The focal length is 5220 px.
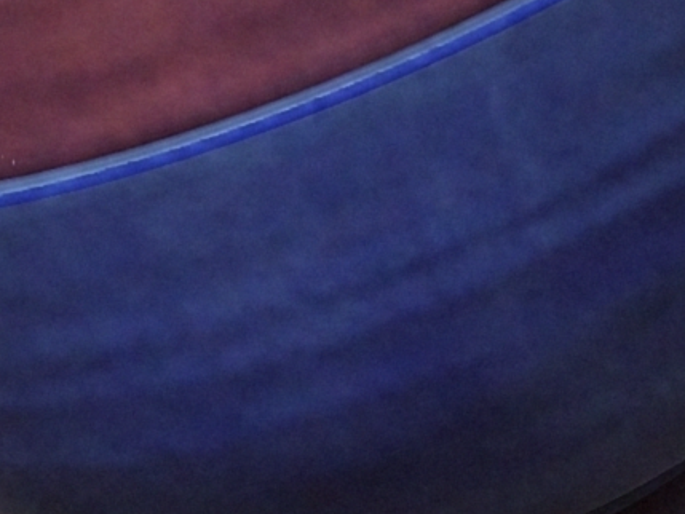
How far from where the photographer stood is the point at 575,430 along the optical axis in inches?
21.37

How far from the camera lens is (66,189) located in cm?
52.0

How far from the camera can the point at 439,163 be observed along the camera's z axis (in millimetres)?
518

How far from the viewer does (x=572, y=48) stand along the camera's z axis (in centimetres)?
51.8

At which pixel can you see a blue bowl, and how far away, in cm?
[540, 310], 52.9 cm

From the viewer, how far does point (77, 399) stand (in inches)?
21.20

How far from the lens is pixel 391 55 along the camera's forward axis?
0.514 meters

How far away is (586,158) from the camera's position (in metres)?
0.523

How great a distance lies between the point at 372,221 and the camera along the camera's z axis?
0.520 metres

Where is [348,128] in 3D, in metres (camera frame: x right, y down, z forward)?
(0.001, -0.013, 0.515)
